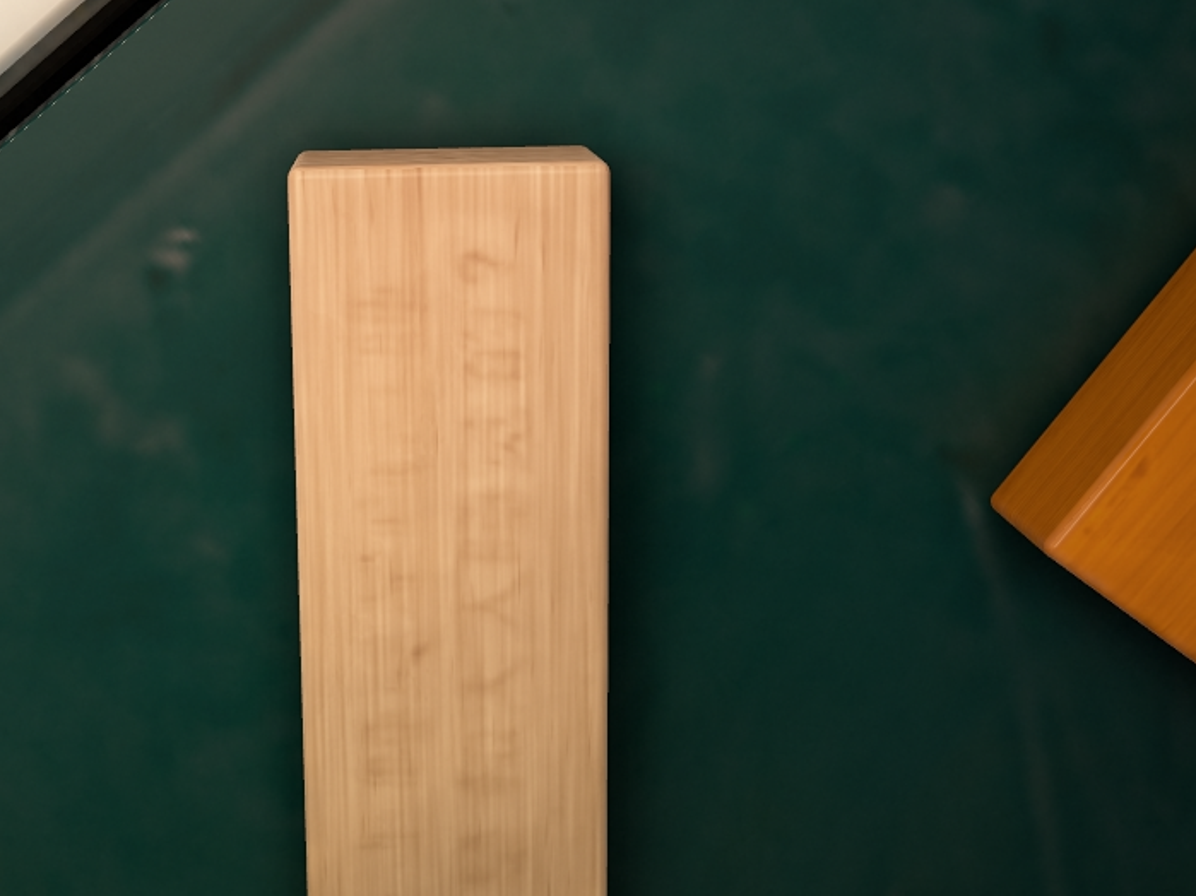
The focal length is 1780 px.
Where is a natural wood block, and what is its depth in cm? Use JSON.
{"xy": [469, 587], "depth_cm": 14.1}
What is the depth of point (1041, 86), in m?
0.148
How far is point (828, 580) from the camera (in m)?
0.156
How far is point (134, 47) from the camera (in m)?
0.149
